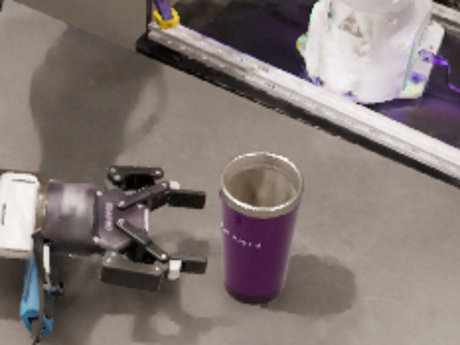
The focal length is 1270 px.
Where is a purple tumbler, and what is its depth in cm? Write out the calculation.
Pixel: (247, 241)
Edges: (221, 228), (295, 228)
Apparent span = 295 - 221 = 74 px
True span: about 7.5 cm
Depth = focal length * true span / apparent span = 1270 * 7.5 / 74 = 128.7 cm
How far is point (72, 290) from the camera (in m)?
1.34
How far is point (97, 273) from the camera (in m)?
1.36
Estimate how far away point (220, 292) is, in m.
1.36
